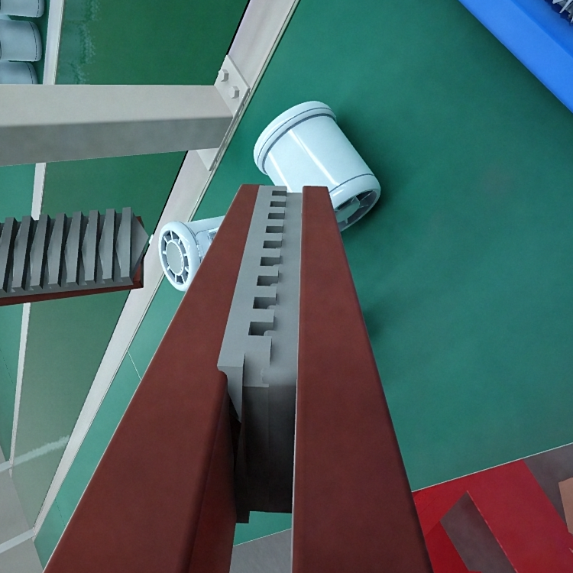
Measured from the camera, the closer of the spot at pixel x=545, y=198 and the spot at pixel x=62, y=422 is the spot at pixel x=545, y=198.
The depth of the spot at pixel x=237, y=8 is 36.3 cm.
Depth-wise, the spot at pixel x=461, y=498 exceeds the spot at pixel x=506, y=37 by 108.8 cm.
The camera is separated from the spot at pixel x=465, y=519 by 129.2 cm.
